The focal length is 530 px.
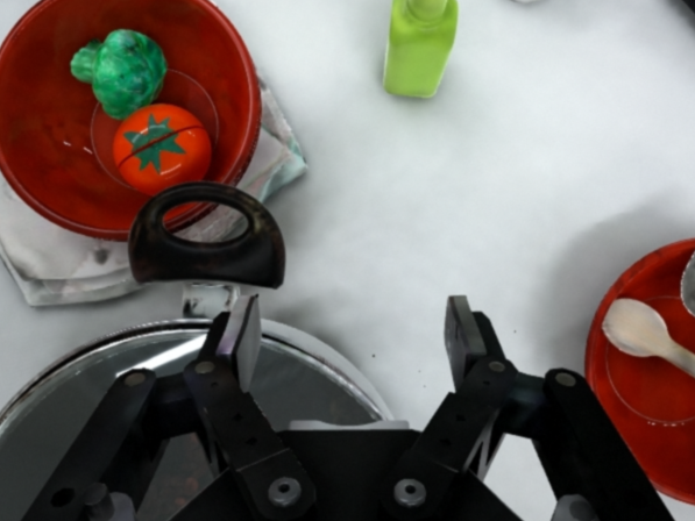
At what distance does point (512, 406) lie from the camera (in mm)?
149

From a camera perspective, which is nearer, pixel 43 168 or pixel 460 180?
pixel 43 168

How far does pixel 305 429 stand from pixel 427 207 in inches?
10.50

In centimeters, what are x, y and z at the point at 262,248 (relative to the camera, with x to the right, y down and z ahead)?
(-4.3, -0.6, 27.0)

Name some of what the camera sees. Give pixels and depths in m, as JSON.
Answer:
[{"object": "wooden utensil", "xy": [625, 315], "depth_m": 0.345}, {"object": "green broccoli toy", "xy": [151, 48], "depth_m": 0.334}, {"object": "red tomato toy", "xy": [165, 121], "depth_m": 0.322}, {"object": "green bottle", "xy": [413, 73], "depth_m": 0.343}]

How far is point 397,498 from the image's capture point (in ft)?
0.346

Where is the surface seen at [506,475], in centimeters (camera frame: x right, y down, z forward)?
(11.2, 15.0, 36.8)

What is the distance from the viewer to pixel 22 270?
35.4cm

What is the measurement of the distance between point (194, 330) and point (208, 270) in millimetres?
31

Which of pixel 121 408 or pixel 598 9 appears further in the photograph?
pixel 598 9

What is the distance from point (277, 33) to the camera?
15.22 inches

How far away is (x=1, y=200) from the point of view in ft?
1.167

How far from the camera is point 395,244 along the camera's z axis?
0.377 m

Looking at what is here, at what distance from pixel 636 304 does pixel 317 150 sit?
24.1cm

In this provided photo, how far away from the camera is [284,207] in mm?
380

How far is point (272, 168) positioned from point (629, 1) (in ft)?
0.955

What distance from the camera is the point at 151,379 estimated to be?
0.149 m

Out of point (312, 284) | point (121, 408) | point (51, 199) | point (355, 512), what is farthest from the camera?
point (312, 284)
